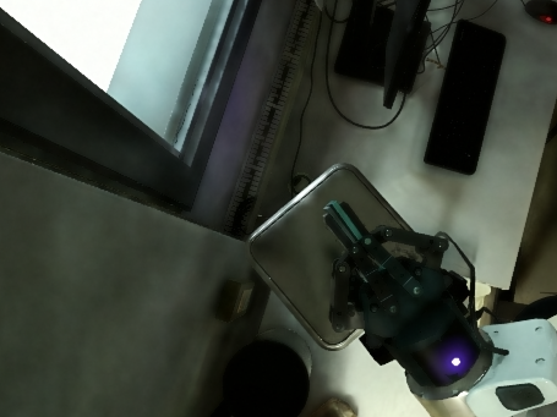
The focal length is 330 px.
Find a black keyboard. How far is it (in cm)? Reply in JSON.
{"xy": [467, 125], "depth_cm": 95.4}
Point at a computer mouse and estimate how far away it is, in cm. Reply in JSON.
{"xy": [536, 6], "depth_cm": 98.1}
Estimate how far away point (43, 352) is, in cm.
23.3
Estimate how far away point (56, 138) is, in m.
0.298
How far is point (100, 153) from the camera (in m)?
0.353
